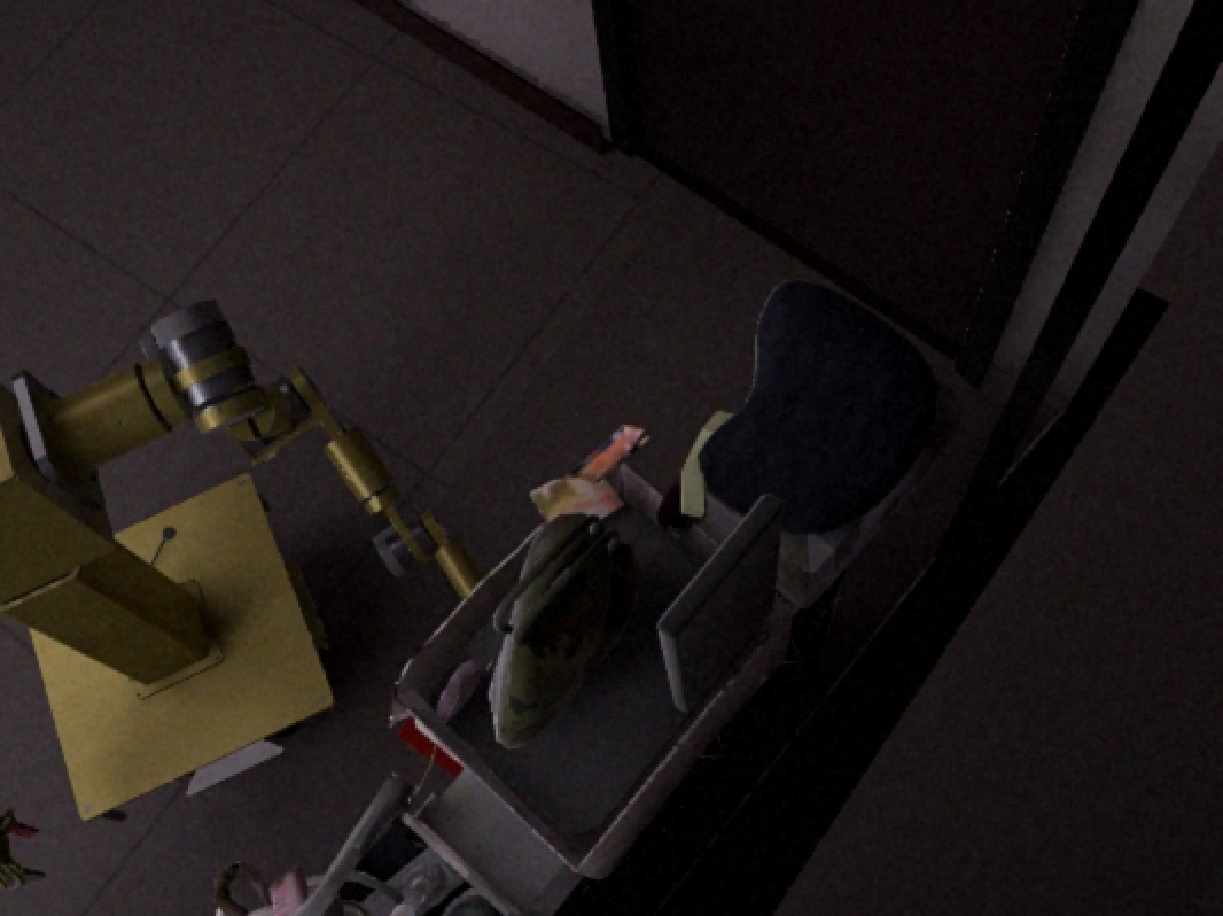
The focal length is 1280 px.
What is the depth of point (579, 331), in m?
2.790
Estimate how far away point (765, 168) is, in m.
2.632
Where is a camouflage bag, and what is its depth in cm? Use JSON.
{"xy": [549, 650], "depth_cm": 126.9}
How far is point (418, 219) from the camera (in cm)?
297.5
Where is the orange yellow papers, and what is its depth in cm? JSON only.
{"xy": [581, 492], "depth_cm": 152.3}
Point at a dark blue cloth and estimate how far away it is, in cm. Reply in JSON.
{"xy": [866, 428], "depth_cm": 140.0}
